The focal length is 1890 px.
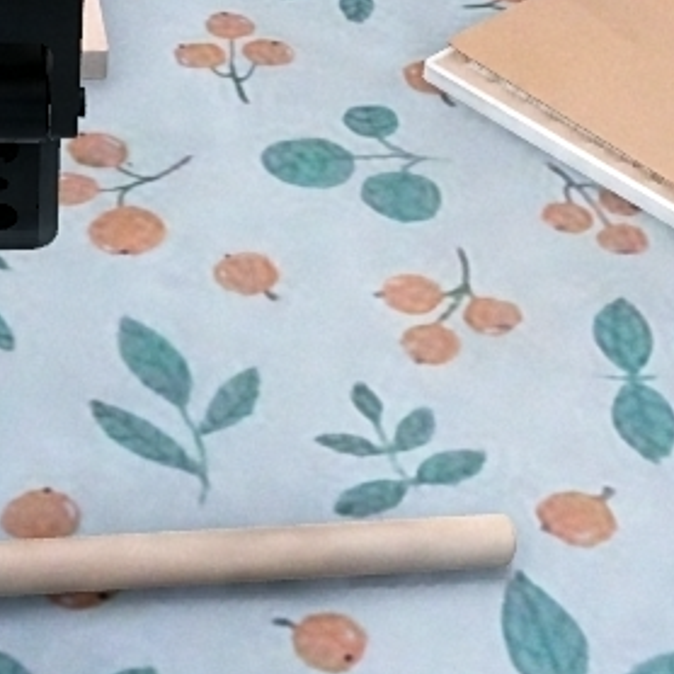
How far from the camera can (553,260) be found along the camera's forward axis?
71.8 cm

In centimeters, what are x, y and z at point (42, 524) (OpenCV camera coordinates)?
(-9.3, 5.9, 59.7)

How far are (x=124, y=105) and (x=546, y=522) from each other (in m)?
0.257

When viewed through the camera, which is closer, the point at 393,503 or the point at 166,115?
the point at 393,503

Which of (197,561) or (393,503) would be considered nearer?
(197,561)

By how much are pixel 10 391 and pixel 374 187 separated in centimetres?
17.7

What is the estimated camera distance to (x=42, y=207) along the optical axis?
35.3 cm

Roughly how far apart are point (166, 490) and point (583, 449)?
0.472ft

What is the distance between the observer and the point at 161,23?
80.4 cm

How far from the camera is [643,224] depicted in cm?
74.0

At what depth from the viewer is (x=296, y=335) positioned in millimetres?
673

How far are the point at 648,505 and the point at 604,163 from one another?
173mm

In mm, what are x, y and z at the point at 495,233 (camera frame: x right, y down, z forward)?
(61, -40, 726)

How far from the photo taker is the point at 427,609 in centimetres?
59.0

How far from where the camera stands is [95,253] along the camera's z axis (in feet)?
2.272

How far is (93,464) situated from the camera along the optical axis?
61.8cm
